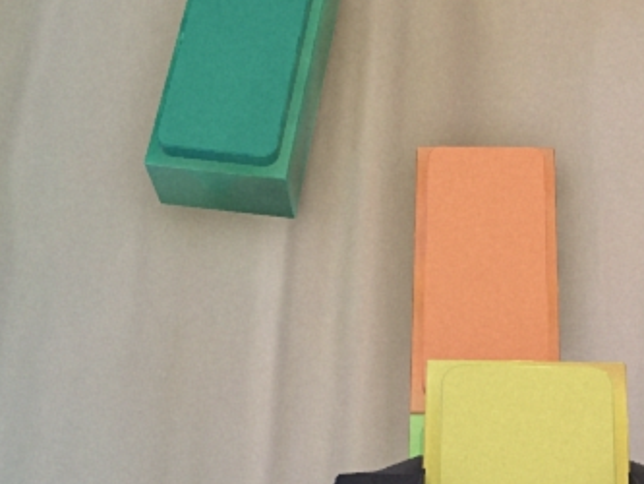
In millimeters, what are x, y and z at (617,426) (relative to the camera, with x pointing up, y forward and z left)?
(-29, 212, -46)

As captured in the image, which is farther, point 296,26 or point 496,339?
point 296,26

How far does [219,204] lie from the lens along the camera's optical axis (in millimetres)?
321

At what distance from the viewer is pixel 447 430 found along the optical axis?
0.209 m

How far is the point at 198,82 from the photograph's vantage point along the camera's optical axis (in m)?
0.312

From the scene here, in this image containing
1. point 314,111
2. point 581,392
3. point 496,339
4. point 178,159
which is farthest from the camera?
point 314,111

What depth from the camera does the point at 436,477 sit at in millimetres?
211

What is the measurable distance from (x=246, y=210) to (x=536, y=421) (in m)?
0.128

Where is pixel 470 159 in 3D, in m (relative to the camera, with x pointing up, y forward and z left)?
(0.018, 0.308, -0.033)

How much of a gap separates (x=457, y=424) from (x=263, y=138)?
11.2 cm

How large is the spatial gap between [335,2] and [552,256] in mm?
87

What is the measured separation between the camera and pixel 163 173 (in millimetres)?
312

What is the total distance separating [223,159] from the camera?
30.7 cm

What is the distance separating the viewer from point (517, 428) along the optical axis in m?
0.208

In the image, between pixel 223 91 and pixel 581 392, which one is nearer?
pixel 581 392

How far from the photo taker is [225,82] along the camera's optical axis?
311 millimetres

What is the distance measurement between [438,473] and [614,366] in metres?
0.032

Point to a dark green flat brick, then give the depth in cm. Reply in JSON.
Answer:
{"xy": [227, 59], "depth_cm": 31.4}
